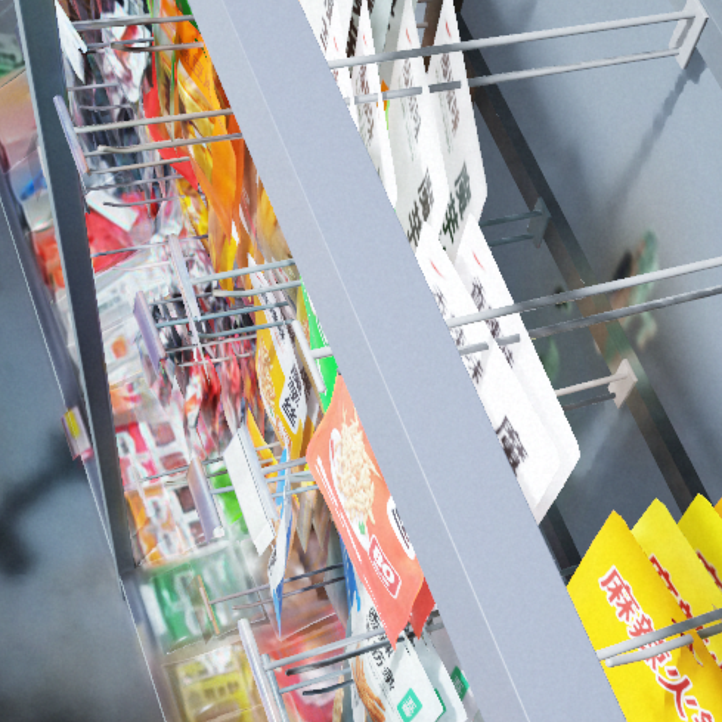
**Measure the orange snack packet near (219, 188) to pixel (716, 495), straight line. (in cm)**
65.4 centimetres.

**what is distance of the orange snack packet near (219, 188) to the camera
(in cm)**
140.5 centimetres.

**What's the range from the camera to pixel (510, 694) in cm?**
34.2 centimetres.

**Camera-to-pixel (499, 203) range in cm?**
132.7 centimetres.

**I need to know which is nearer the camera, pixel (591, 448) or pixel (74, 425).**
Pixel (591, 448).

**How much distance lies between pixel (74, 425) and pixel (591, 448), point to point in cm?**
131.9 centimetres.

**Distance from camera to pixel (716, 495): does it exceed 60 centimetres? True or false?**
True.

